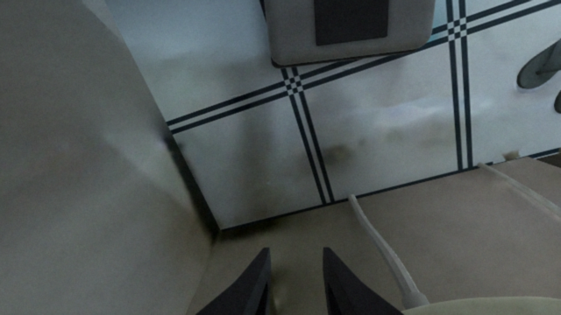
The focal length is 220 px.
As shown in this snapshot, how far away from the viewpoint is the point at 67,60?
606 millimetres

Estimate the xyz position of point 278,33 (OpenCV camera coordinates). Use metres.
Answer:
(-0.006, -0.358, 0.643)

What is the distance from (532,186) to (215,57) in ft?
4.031

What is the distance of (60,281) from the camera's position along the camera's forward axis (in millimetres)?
457

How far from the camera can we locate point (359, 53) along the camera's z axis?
0.669 meters

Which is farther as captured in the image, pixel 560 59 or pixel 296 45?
pixel 560 59

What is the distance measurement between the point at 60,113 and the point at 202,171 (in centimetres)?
53.8

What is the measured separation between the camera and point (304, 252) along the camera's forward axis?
2.742 feet

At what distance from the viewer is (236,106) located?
914 mm

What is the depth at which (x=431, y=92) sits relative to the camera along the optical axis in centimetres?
85.7

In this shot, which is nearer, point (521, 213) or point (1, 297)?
point (1, 297)

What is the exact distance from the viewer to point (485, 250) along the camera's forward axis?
62.4 cm

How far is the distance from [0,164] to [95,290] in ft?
1.066

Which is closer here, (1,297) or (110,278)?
(1,297)

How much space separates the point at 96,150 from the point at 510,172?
4.692 feet

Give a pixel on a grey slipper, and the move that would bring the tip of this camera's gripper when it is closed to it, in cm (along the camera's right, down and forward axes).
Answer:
(549, 66), offset (92.2, -36.3, 66.3)

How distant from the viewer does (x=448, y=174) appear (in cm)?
97.1

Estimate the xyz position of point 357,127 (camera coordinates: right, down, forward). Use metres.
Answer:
(0.316, -0.125, 0.919)
